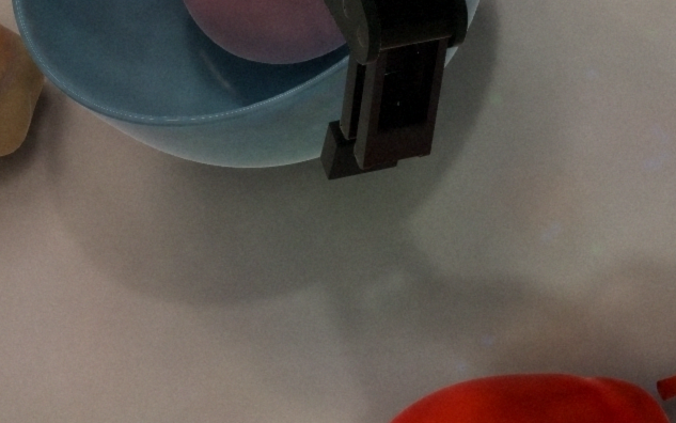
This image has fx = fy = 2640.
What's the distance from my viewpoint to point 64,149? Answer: Roughly 862 mm.
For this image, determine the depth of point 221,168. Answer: Roughly 832 mm.
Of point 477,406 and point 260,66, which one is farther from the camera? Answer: Point 260,66.
